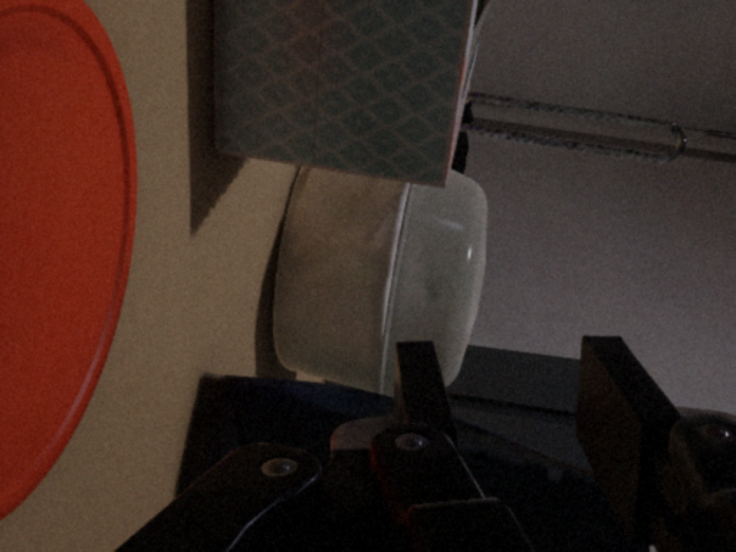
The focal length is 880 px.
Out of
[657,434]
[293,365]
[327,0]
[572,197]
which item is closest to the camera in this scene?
[657,434]

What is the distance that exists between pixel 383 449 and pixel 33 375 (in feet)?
0.603

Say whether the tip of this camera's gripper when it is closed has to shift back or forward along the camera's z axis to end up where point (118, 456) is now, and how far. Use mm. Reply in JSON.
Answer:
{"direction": "forward", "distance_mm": 211}

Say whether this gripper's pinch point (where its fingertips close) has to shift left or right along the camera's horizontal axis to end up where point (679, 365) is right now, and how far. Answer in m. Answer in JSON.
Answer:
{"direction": "right", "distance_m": 0.491}

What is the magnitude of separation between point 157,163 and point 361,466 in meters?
0.268

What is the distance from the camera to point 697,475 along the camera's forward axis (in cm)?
11.2

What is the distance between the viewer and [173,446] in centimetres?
45.9

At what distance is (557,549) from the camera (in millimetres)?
487

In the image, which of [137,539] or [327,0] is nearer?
[137,539]

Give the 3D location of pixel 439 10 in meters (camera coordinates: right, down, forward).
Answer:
(0.031, -0.117, 0.388)

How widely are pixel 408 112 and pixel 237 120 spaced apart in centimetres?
8.5

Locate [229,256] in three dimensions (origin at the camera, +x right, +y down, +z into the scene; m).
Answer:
(-0.080, -0.011, 0.506)

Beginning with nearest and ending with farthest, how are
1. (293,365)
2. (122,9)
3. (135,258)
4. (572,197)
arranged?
(122,9)
(135,258)
(293,365)
(572,197)

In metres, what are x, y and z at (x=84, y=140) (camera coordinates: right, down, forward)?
(-0.089, -0.043, 0.277)

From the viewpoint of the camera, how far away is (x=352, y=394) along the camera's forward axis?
19.29 inches

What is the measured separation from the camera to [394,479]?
4.38 inches

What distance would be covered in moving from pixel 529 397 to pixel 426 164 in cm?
61.3

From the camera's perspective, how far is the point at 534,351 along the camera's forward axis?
145.3 centimetres

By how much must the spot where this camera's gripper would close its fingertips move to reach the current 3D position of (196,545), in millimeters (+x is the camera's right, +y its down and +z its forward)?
(-45, 10, -70)

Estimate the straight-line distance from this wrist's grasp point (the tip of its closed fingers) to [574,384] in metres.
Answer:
0.872

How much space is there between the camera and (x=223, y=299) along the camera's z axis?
0.509 m

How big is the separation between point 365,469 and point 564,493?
1.290 ft

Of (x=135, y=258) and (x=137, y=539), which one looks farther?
(x=135, y=258)

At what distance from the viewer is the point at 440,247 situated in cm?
62.4

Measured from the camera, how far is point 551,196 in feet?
6.858

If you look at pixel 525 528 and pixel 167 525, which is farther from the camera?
pixel 525 528

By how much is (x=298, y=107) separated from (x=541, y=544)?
0.272 metres
